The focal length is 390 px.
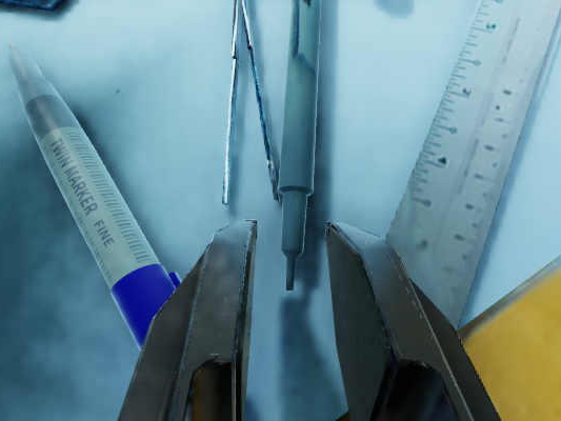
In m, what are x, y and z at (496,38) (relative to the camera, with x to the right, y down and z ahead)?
(0.067, -0.053, 0.121)

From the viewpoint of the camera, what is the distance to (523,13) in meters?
0.121

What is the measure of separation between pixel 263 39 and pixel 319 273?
8.5cm

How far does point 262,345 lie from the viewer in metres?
0.110

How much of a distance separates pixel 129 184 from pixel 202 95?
40 mm

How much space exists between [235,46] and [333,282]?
0.285 ft

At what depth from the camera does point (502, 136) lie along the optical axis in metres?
0.112

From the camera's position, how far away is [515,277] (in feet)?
0.341

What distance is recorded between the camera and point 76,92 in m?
0.146

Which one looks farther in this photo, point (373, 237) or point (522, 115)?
point (522, 115)

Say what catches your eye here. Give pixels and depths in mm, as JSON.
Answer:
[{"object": "metal tweezers", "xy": [237, 49], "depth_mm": 133}, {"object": "grey-green pen", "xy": [297, 154], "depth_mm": 112}]

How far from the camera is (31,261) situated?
12.9 centimetres

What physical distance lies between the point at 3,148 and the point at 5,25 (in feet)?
0.190

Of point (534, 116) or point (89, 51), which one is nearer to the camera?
point (534, 116)

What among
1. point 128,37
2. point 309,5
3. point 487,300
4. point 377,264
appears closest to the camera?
point 377,264

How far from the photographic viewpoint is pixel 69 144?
0.122 metres

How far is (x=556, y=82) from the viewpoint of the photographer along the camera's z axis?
0.117 metres

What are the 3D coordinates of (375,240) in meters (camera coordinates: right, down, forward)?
(0.020, 0.006, 0.082)
